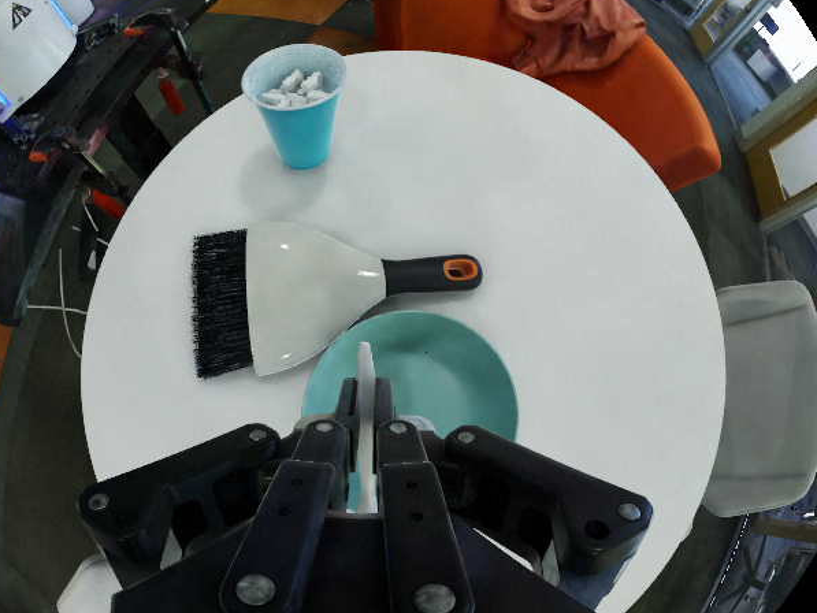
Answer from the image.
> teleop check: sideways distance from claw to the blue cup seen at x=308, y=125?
left by 5.8 centimeters
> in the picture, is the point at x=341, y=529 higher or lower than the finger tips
lower
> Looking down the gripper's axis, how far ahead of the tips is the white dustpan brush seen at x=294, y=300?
16.0 centimeters
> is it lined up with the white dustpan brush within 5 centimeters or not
no
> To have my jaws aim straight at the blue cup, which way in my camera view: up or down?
up
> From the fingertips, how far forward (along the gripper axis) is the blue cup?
17.6 centimeters
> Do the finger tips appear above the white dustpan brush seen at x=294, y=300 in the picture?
no
